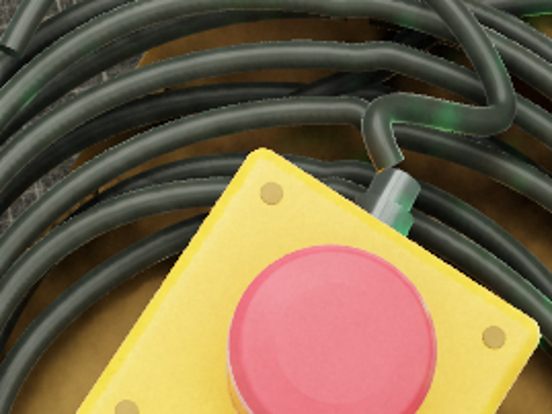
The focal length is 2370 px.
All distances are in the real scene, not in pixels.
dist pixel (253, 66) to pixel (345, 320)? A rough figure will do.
12 cm.
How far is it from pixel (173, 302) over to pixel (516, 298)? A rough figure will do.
9 cm.
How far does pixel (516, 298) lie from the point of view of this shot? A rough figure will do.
55 cm.
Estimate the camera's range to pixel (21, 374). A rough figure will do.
55 cm.
